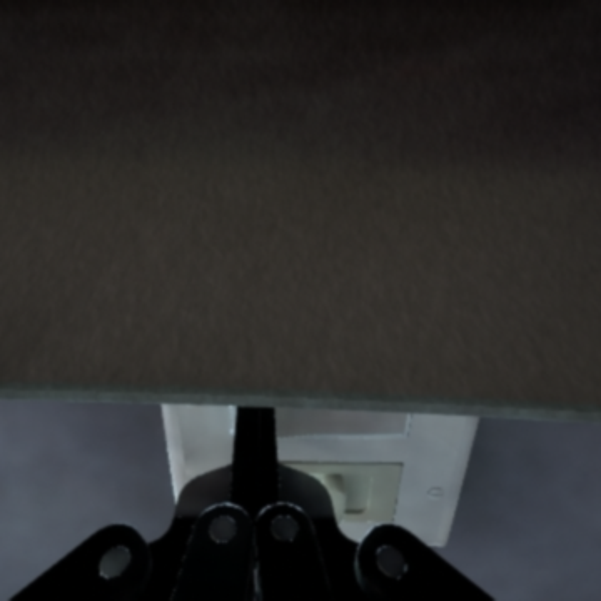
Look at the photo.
(1) sideways offset pixel x=55, y=116 vs gripper
Solution: Left: 51 millimetres.
(2) Say whether pixel x=468, y=20 is left of the gripper. (yes/no)
Solution: No.
(3) Compute the lateral displacement of pixel x=47, y=59 from the center of the fingertips.
Solution: Left: 53 millimetres.
(4) For this image, determine the depth of pixel x=47, y=59.
Solution: Around 92 millimetres.
